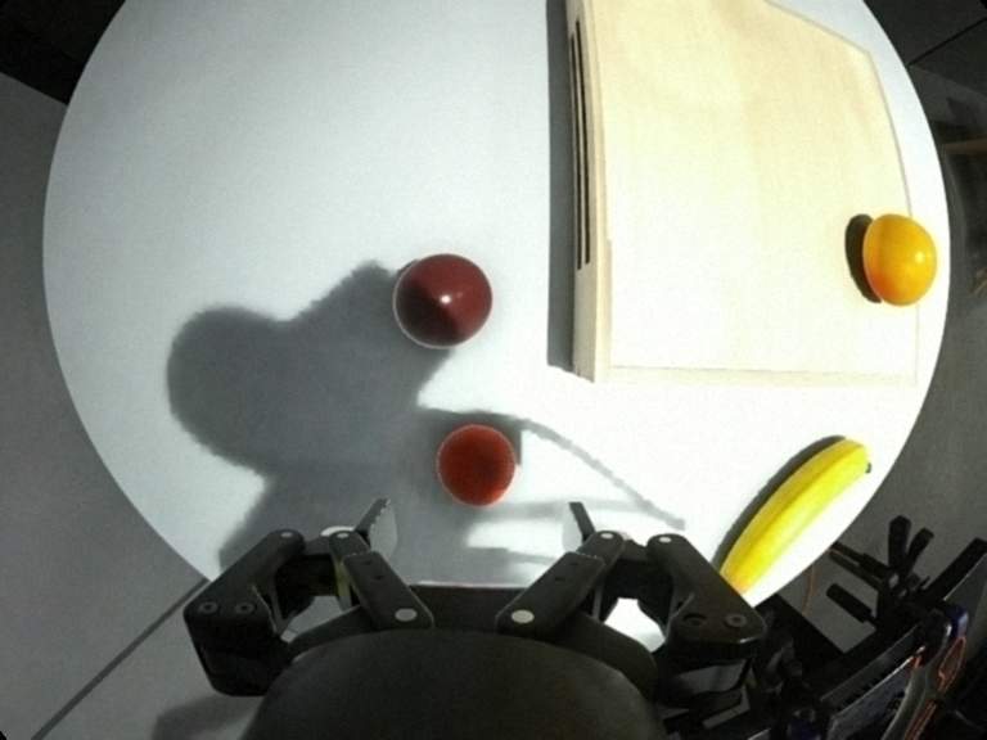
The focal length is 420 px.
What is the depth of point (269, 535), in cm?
11.9
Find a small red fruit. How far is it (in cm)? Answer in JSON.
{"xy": [482, 474], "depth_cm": 21.8}
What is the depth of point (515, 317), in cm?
25.3
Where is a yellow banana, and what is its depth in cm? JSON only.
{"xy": [748, 563], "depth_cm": 23.8}
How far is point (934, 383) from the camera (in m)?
1.034
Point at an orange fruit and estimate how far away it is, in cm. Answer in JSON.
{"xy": [907, 269], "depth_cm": 16.0}
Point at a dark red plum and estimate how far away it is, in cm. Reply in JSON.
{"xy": [441, 311], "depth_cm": 20.5}
